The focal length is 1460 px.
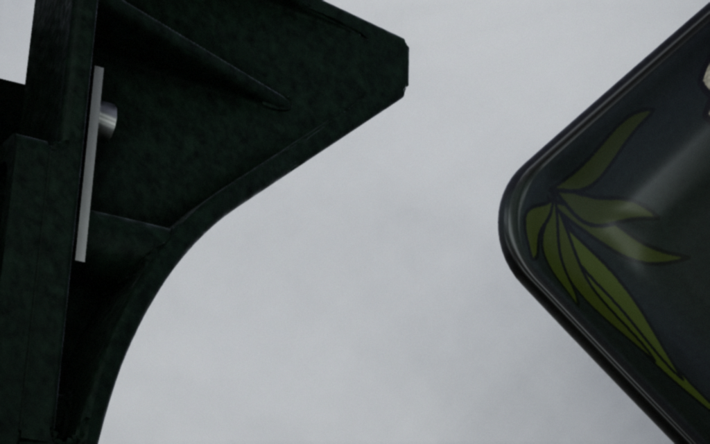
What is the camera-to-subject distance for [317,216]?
0.58 meters

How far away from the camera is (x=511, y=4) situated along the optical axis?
2.040 ft

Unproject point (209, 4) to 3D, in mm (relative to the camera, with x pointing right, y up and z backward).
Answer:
(-26, 39, -265)

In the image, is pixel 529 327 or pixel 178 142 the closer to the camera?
pixel 178 142

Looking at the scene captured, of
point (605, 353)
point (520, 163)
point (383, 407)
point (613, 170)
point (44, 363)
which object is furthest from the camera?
point (520, 163)

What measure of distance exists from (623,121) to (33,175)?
0.640 ft

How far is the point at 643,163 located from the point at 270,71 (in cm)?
14.1

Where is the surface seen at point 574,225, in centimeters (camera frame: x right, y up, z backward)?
(5.5, -0.1, -36.8)

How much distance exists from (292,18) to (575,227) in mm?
121

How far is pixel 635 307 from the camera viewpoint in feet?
1.20

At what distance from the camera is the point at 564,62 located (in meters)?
0.61

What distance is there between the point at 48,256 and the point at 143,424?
1.139ft

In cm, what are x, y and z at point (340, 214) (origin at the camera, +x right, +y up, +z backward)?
(-0.6, 0.3, -58.4)

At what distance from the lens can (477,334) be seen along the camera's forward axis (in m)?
0.57

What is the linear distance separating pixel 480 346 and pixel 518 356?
0.051ft

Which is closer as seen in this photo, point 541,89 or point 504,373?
point 504,373

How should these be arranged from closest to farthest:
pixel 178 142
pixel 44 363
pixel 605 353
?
pixel 44 363 < pixel 178 142 < pixel 605 353

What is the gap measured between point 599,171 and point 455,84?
241 millimetres

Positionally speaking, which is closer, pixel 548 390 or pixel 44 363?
pixel 44 363

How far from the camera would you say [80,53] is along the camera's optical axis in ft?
0.74

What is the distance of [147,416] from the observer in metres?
0.55

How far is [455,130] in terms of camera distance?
59.9 cm

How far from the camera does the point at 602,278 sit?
0.37 metres
